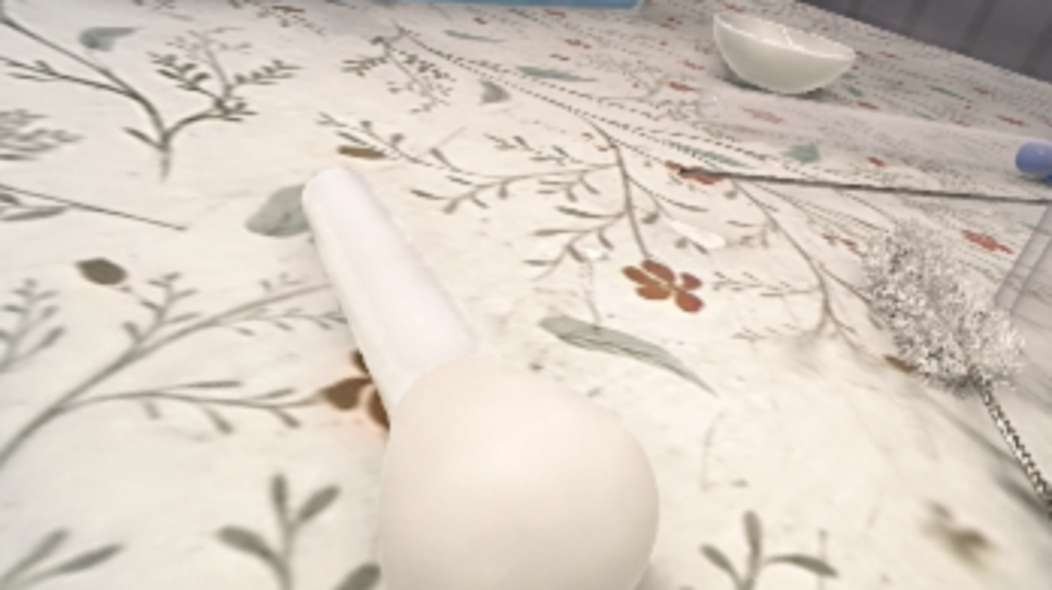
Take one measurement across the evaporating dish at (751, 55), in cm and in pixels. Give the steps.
Real span ~ 5.4 cm
Opposite edges: (716, 41), (840, 74)
Span in the image = sqrt((840 - 716)**2 + (74 - 41)**2) = 128 px
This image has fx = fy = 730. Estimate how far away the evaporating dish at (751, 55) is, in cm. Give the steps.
Distance = focal length * real span / span in the image = 730 * 5.4 / 128 = 30.8 cm
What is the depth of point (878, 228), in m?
0.21
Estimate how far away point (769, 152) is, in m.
0.25
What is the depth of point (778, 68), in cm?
30.4
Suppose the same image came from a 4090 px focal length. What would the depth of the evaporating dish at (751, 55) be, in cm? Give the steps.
Distance = focal length * real span / span in the image = 4090 * 5.4 / 128 = 172.5 cm
